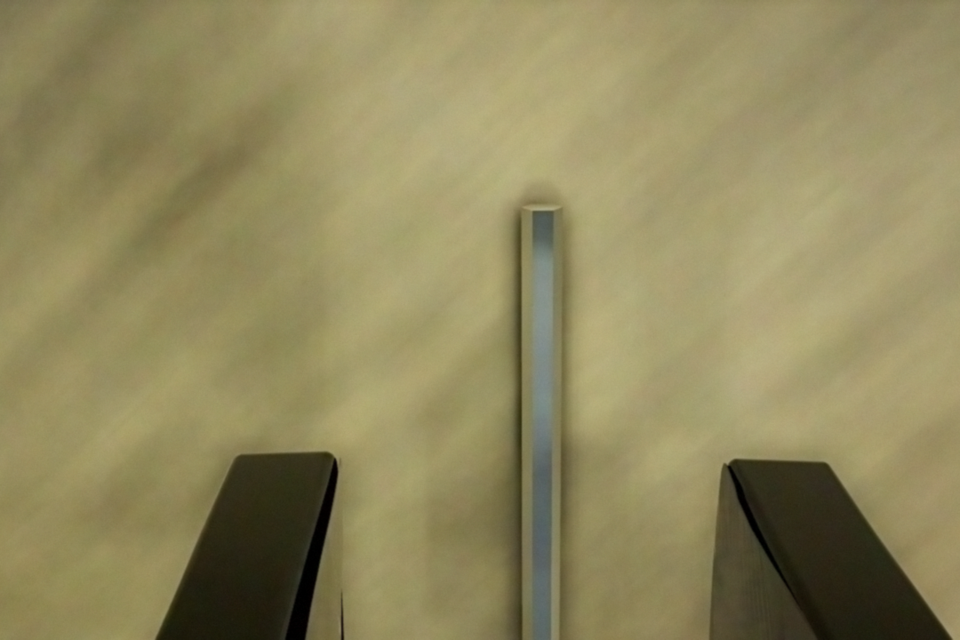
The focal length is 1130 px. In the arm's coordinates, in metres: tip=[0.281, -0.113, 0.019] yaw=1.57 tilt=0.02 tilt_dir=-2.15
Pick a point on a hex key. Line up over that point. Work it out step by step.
Hex key: pixel (548, 344)
Spot straight below the gripper: (523, 476)
Gap right in the image ≈ 0.001 m
Gap up in the image ≈ 0.012 m
Image right, in the arm's axes = (cos(yaw), sin(yaw)) = (cos(1.57), sin(1.57)) = (0.001, 1.000)
Image up, in the arm's axes = (-sin(yaw), cos(yaw)) = (-1.000, 0.001)
Move = gap right * image right + gap up * image up = 0.001 * (0.001, 1.000) + 0.012 * (-1.000, 0.001) = (-0.012, 0.001) m
Goal = tip + move = (0.281, -0.113) + (-0.012, 0.001) = (0.269, -0.112) m
Length of the move = sqrt((-0.012)^2 + 0.001^2) = 0.012 m
Lined up to begin with (within 0.02 m)? 0.012 < 0.02, so yes
